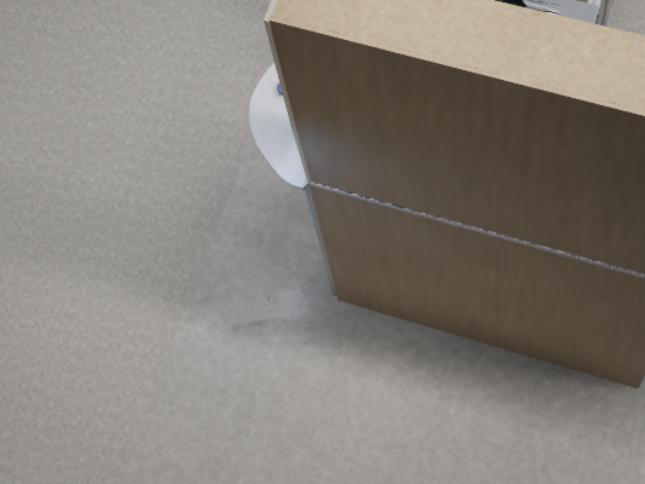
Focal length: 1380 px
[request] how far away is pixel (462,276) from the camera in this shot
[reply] Approx. 230 centimetres
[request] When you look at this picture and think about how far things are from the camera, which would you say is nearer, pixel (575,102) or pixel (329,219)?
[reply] Pixel (575,102)
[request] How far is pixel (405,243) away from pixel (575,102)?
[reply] Approx. 68 centimetres
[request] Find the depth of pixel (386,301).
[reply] Approx. 257 centimetres
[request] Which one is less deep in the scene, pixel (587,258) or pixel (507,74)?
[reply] Pixel (507,74)
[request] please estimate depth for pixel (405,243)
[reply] Approx. 225 centimetres
